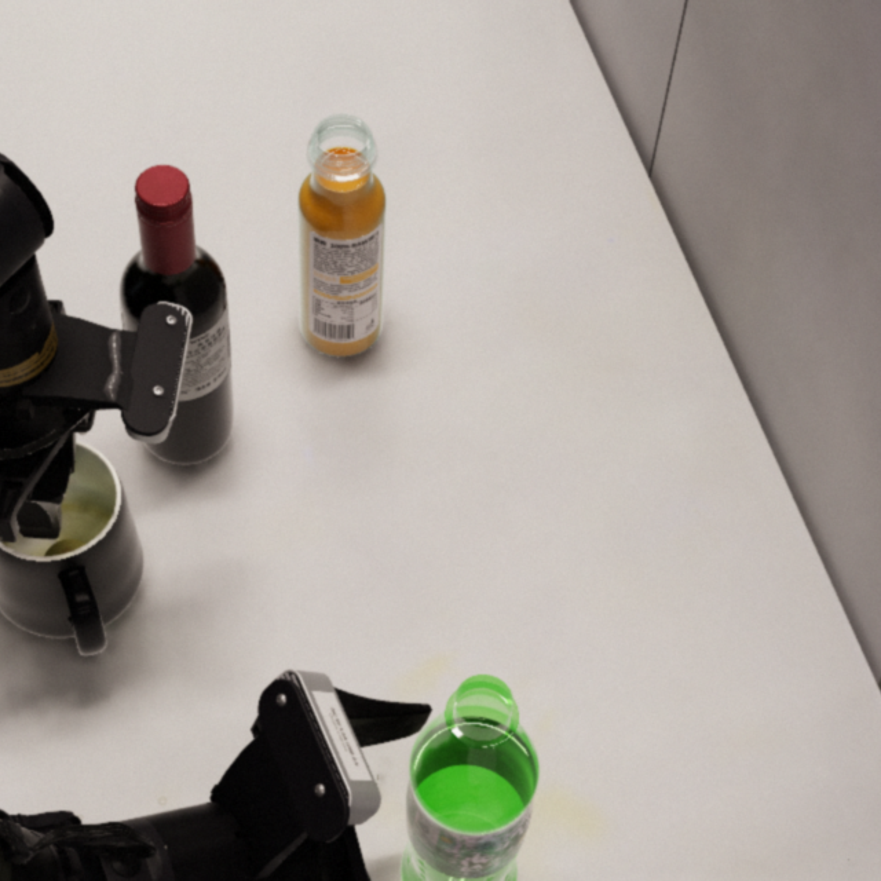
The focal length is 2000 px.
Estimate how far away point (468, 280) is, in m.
1.329
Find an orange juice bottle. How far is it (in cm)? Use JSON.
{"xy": [342, 165], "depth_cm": 114.6}
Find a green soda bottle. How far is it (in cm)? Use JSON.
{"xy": [468, 812], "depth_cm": 93.8}
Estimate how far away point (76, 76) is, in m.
1.420
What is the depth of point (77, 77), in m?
1.419
